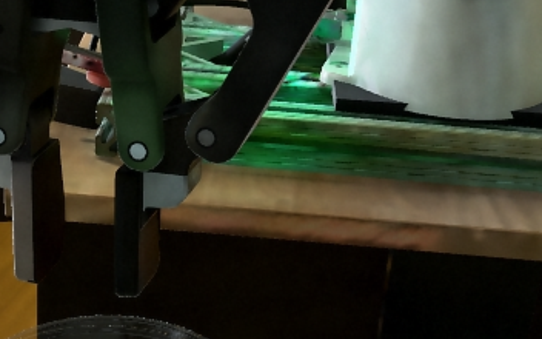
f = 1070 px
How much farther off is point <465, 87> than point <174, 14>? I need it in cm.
Around 45.1 centimeters

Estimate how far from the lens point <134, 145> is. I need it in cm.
Around 27.3 centimeters

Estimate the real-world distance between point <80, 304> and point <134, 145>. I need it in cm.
Around 49.4 centimeters

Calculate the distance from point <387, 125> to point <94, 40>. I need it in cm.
Around 22.8 centimeters

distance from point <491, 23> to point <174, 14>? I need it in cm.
Around 47.9 centimeters

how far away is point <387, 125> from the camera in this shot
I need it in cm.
Around 73.1 centimeters

